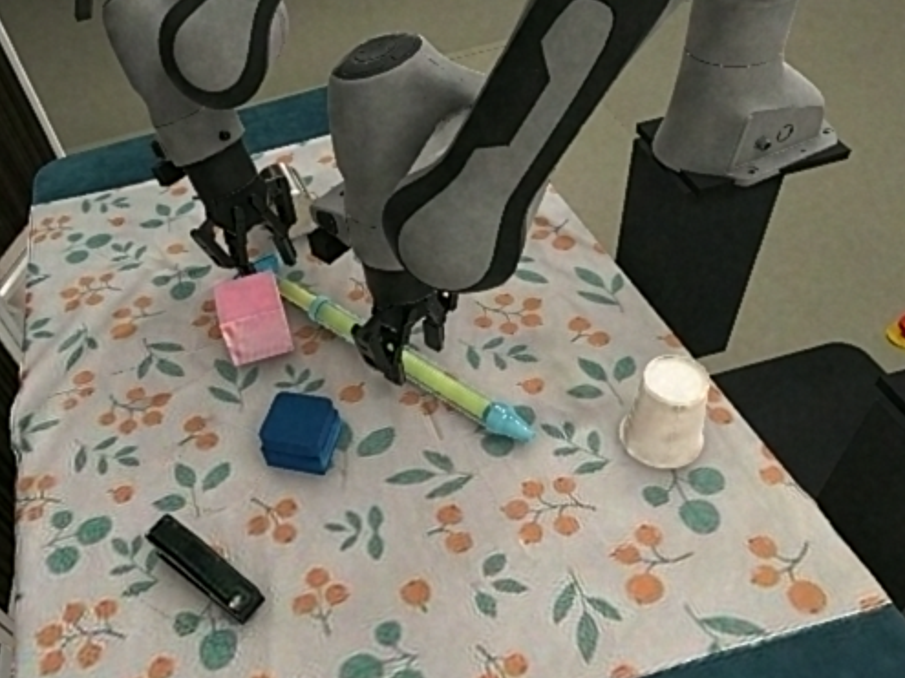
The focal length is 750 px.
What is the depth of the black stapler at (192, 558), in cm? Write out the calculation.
Real size ≈ 12.1 cm
Edge pixels: (153, 526), (255, 611)
Size in the image = √((255 − 153)² + (611 − 526)²) = 133 px
Distance from the camera = focal length × real size ÷ size in the image = 750 × 12.1 ÷ 133 = 68.2 cm
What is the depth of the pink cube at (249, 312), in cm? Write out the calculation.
Real size ≈ 9.5 cm
Edge pixels: (240, 278), (262, 357)
Size in the image = √((262 − 240)² + (357 − 278)²) = 82 px
Distance from the camera = focal length × real size ÷ size in the image = 750 × 9.5 ÷ 82 = 86.9 cm
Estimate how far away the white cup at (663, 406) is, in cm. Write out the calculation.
Real size ≈ 10.7 cm
Edge pixels: (658, 467), (669, 354)
Size in the image = √((669 − 658)² + (467 − 354)²) = 114 px
Distance from the camera = focal length × real size ÷ size in the image = 750 × 10.7 ÷ 114 = 70.4 cm
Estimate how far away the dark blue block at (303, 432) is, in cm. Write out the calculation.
Real size ≈ 8.0 cm
Edge pixels: (261, 425), (338, 438)
Size in the image = √((338 − 261)² + (438 − 425)²) = 78 px
Distance from the camera = focal length × real size ÷ size in the image = 750 × 8.0 ÷ 78 = 76.9 cm
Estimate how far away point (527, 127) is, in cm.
43.0
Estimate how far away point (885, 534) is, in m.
0.759
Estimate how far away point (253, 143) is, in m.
1.192
